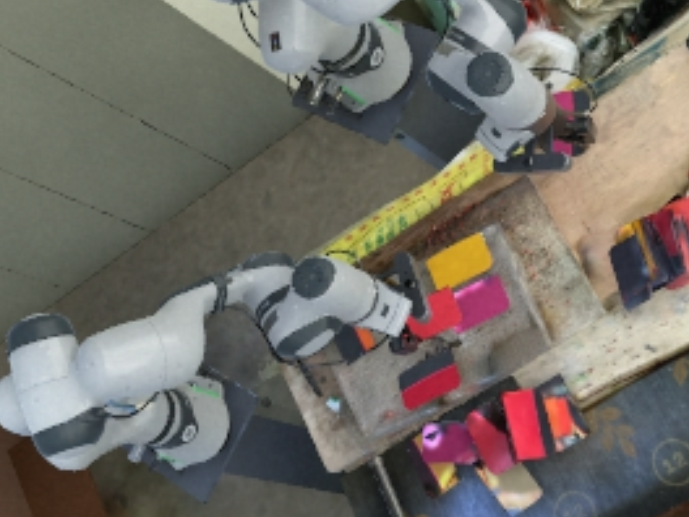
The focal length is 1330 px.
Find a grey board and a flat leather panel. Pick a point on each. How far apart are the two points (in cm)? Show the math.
Grey board: pixel (486, 351), depth ≈ 230.4 cm
Flat leather panel: pixel (481, 426), depth ≈ 228.8 cm
Difference across the image ≈ 13.0 cm
Depth difference = 230.4 - 228.8 = 1.6 cm
Total distance = √(difference across the image² + depth difference²) = √(13.0² + 1.6²) = 13.1 cm
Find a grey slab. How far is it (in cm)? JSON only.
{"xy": [421, 238], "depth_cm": 244.6}
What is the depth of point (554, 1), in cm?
322.5
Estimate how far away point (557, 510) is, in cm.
222.6
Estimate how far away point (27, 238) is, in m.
3.520
